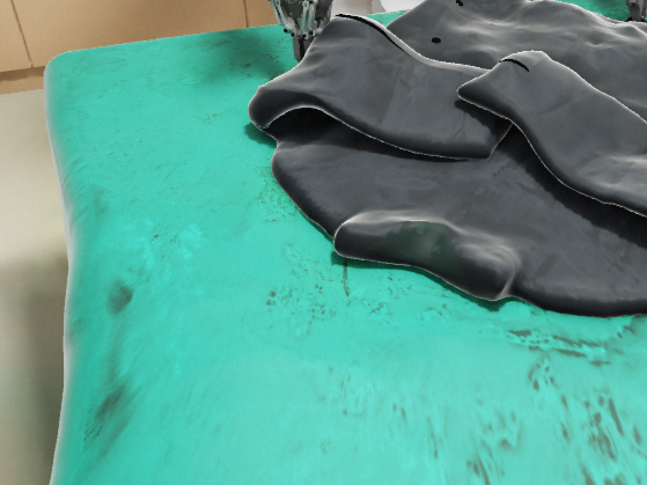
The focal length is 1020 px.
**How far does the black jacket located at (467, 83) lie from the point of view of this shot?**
122 centimetres

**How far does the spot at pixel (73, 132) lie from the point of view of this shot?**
135 centimetres

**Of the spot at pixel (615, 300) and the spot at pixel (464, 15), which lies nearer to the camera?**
The spot at pixel (615, 300)

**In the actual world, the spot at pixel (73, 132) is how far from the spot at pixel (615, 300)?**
73 centimetres

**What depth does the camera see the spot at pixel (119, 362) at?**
103 centimetres

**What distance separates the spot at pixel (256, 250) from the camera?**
113 centimetres

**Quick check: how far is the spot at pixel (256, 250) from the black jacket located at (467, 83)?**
33 centimetres

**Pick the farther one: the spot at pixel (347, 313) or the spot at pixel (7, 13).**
The spot at pixel (7, 13)

